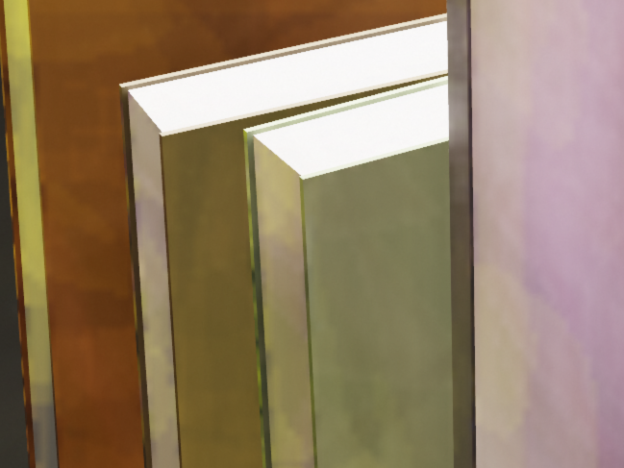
> Could you work out the distance between the surface at 37,98 and the surface at 470,441? Measure in m. Format: JSON
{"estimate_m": 0.3}
> Could you work out the distance between the surface at 192,161 and the surface at 23,366? Measure in m. Format: JSON
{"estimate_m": 0.2}
> Could you work out the distance between the surface at 116,34 and the surface at 418,437? Measure in m. Format: JSON
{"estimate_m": 0.2}
> how much farther is the surface at 154,392 compared to the surface at 470,441
Measure in m. Format: JSON
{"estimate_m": 0.2}
> What is the depth value of the surface at 23,366? Measure in m. Format: JSON
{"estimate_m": 1.6}
> Depth to the surface at 192,161, please. Measure in m. Format: JSON
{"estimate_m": 1.4}
> What is the depth value of the surface at 37,98? Measure in m. Format: JSON
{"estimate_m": 1.5}
> How far does the surface at 418,437 lie from the point of view of this shot? Measure in m. Format: JSON
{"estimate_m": 1.3}
